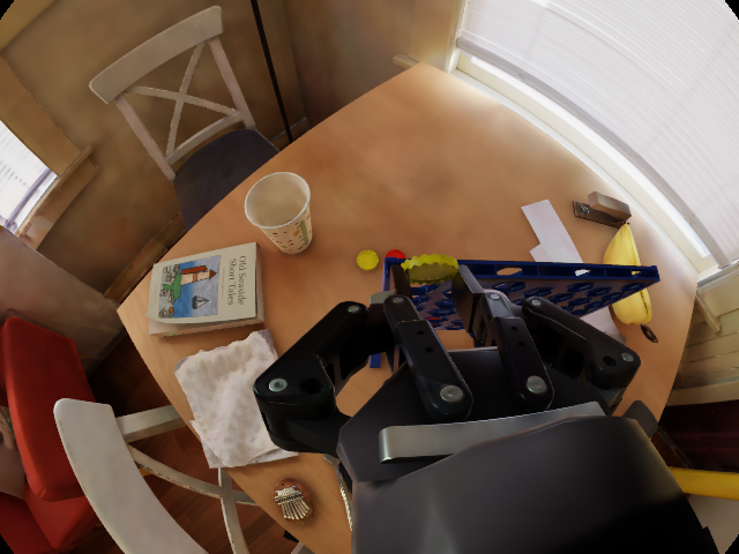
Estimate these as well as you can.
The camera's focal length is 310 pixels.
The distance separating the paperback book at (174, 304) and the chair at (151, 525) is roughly 323 mm.
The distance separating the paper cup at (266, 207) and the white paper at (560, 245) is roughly 493 mm.
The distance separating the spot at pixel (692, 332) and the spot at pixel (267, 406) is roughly 1137 mm.
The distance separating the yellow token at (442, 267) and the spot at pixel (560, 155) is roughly 607 mm.
